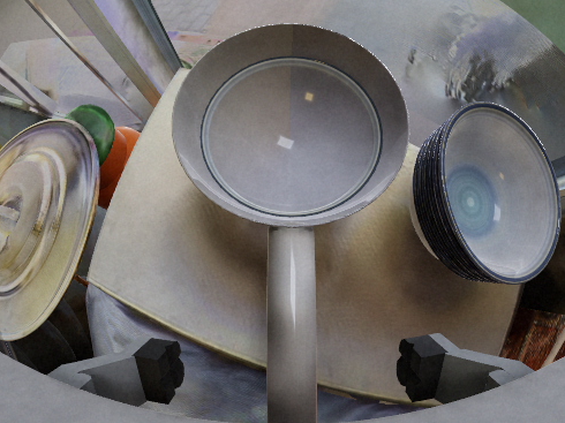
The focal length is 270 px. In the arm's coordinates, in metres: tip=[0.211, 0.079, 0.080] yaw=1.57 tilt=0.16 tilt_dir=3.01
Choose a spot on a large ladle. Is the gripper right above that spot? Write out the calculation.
Large ladle: pixel (287, 301)
Going straight down, the gripper lands at: (287, 312)
Error right in the picture ≈ 0.000 m
Error up in the picture ≈ 0.007 m
Picture right, in the arm's axes = (cos(yaw), sin(yaw)) = (cos(1.57), sin(1.57)) = (0.001, 1.000)
Picture up, in the arm's axes = (-sin(yaw), cos(yaw)) = (-1.000, 0.001)
Move = error right * picture right + error up * picture up = 0.000 * (0.001, 1.000) + 0.007 * (-1.000, 0.001) = (-0.007, 0.000) m
Goal = tip + move = (0.211, 0.079) + (-0.007, 0.000) = (0.204, 0.079) m
Length of the move = sqrt((-0.007)^2 + 0.000^2) = 0.007 m
Lined up (within 0.02 m)? 0.007 < 0.02, so yes
